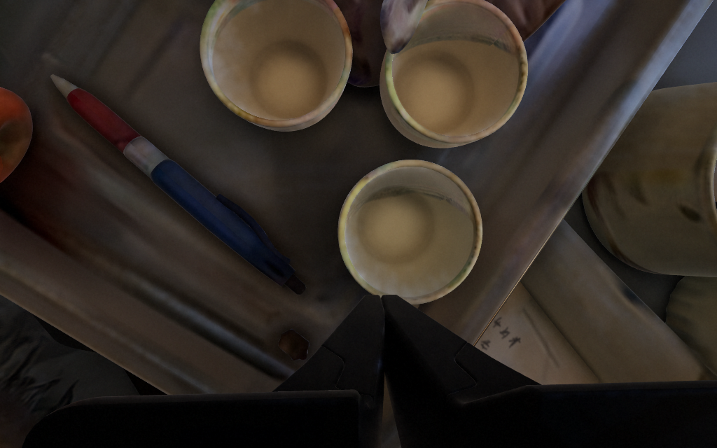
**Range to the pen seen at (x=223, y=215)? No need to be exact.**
It's roughly 20 cm from the lens.

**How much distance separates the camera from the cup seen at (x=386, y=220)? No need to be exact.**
Estimated at 21 cm.

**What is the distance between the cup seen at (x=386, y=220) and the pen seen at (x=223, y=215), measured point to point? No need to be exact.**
Just about 8 cm.

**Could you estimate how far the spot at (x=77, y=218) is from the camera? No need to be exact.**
The spot at (x=77, y=218) sits about 21 cm away.

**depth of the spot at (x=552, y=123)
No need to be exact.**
It's roughly 21 cm from the lens.

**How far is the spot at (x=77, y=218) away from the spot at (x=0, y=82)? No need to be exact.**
Approximately 7 cm.

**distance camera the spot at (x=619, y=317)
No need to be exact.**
The spot at (x=619, y=317) sits about 20 cm away.

